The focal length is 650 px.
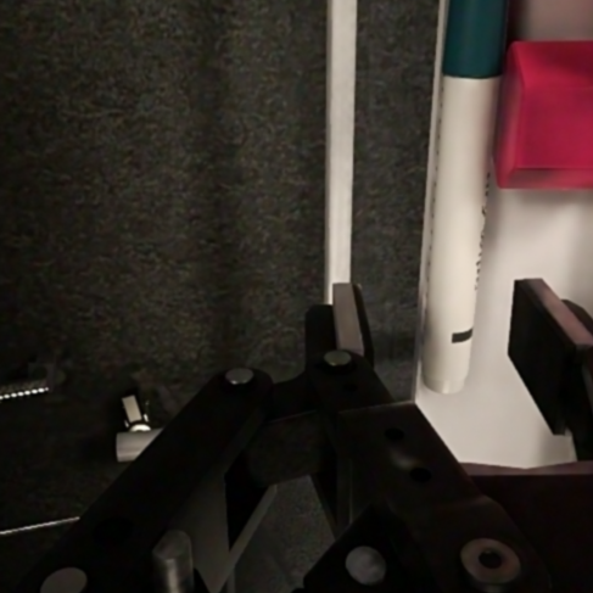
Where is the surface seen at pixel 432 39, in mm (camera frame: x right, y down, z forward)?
(177, -334, 826)

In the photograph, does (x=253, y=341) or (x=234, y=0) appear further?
(x=253, y=341)

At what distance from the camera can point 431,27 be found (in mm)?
820

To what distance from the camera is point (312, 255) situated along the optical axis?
0.918 m

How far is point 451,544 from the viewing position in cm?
7.4

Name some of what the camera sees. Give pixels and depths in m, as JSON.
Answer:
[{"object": "white marker", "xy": [460, 214], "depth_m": 0.184}]

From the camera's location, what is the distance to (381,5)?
0.798 m

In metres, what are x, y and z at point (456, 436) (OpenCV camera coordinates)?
(0.058, 0.050, 0.236)

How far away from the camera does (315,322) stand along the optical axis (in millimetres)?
154

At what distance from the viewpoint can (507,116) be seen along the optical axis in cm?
16.9

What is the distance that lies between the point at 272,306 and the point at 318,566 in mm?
856

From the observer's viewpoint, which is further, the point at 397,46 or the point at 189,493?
the point at 397,46

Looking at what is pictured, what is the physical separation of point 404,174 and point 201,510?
839mm

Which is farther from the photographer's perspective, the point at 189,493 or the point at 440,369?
the point at 440,369

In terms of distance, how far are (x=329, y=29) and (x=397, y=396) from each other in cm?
61.4

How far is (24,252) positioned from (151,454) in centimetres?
81.5

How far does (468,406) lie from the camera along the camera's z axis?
232 mm

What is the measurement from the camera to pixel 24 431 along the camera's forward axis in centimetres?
94.6
